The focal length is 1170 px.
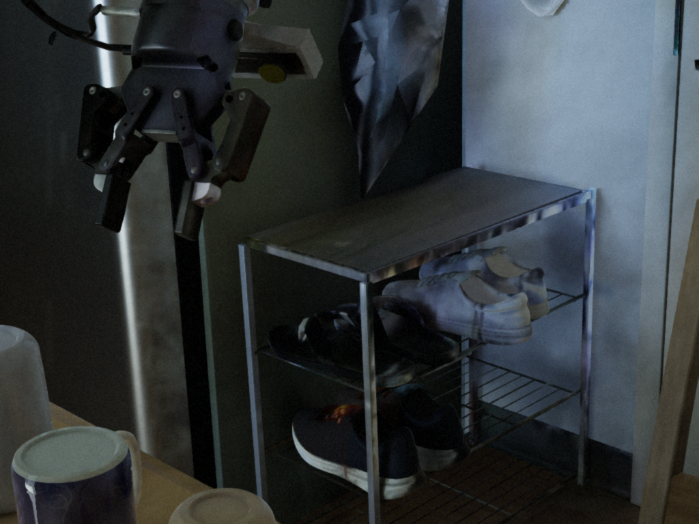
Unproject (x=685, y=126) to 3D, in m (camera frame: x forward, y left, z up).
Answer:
(2.047, -0.590, 0.238)

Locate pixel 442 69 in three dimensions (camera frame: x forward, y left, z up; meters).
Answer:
(2.348, -0.188, 0.387)

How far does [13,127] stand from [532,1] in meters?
0.978

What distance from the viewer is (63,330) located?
7.002ft

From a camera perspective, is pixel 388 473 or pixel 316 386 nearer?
pixel 388 473

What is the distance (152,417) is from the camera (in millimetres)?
2028

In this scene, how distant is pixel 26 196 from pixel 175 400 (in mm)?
458

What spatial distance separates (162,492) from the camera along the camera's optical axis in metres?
0.890

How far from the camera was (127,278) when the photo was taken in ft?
6.376

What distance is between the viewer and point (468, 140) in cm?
242.6

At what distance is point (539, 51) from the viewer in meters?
2.243

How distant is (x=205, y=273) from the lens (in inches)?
79.59

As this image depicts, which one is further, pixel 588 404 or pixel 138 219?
pixel 588 404

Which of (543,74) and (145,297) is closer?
(145,297)

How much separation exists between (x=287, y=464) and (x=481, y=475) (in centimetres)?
45.4

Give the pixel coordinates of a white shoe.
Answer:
(505, 312)

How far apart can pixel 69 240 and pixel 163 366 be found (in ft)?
0.901

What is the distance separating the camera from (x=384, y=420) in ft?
6.600
